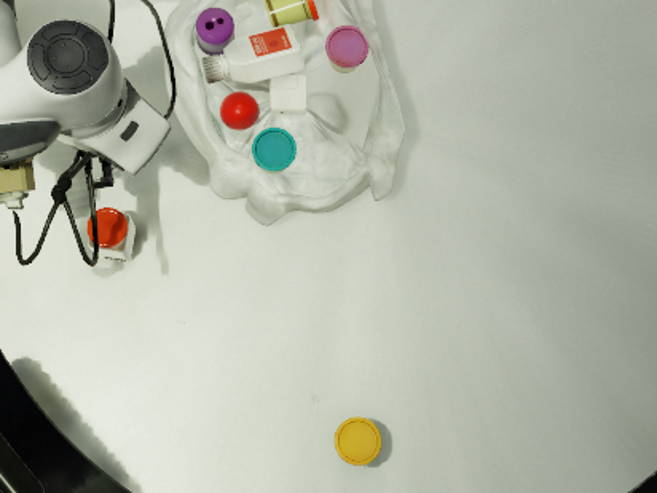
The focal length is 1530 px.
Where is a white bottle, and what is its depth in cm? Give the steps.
Location: (247, 59)
Endpoints: (222, 65), (299, 46)
Apparent size = sqrt((299 - 222)^2 + (65 - 46)^2) = 79 px
True size: about 9.3 cm
Depth = focal length * true size / apparent size = 1530 * 9.3 / 79 = 180.1 cm
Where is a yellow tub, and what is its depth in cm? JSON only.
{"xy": [289, 7], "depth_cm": 179.6}
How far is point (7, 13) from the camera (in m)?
1.41
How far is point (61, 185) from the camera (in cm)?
142.8
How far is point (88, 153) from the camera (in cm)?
148.2
